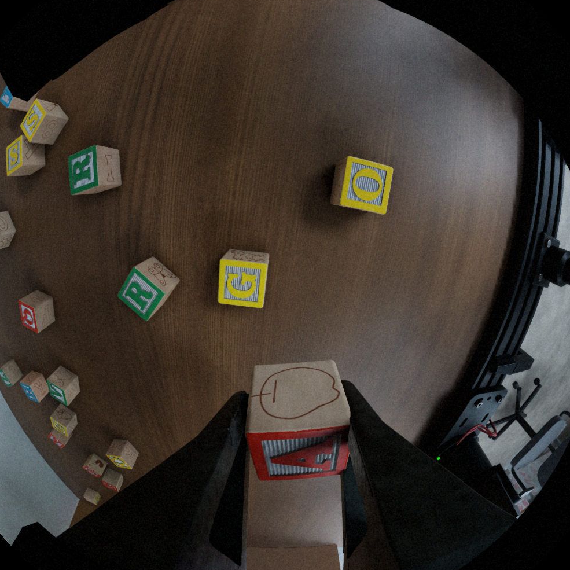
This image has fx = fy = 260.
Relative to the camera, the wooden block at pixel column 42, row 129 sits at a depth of 12 centimetres.
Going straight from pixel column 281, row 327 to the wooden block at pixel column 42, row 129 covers 27 centimetres.
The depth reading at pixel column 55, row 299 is 19 centimetres.
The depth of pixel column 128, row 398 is 23 centimetres.
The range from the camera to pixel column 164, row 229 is 17 centimetres.
